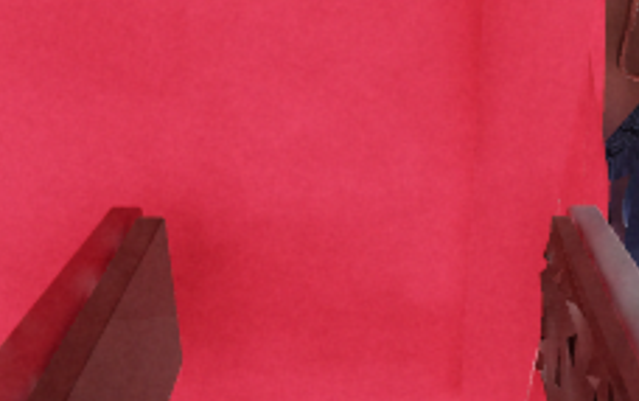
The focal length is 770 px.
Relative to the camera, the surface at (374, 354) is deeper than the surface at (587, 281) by 3.6 cm.
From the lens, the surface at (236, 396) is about 11.8 cm away.
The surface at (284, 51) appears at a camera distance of 9.8 cm.
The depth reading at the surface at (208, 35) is 9.9 cm.
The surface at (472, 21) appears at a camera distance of 9.8 cm.
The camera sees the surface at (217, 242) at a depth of 11.1 cm.
